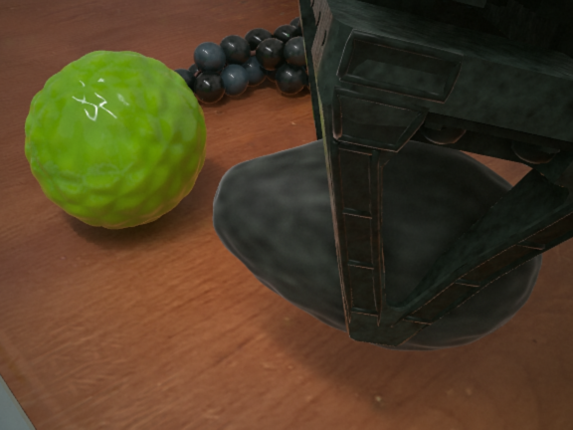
Prompt: The green round fruit located at (89, 161): less than 18 inches from camera?
A) Yes
B) No
Response: A) Yes

Prompt: How far from the camera would you say the surface at (391, 93) is?
A) 3.8 inches
B) 1.8 inches
Response: A) 3.8 inches

Prompt: Looking at this photo, is the surface at (543, 282) farther from the camera than the surface at (542, 426)?
A) No
B) Yes
Response: B) Yes

Prompt: depth of the surface at (521, 151)
A) 2.9 inches
B) 4.3 inches
C) 6.3 inches
D) 2.0 inches
Response: B) 4.3 inches

Prompt: By what amount is the surface at (219, 87) deeper than the surface at (413, 300)?
A) 8.4 inches
B) 4.5 inches
Response: A) 8.4 inches

Prompt: Quick check: how far is the green round fruit located at (89, 161) from the surface at (391, 93)?
A) 3.9 inches
B) 5.9 inches
C) 9.0 inches
D) 2.6 inches
Response: B) 5.9 inches

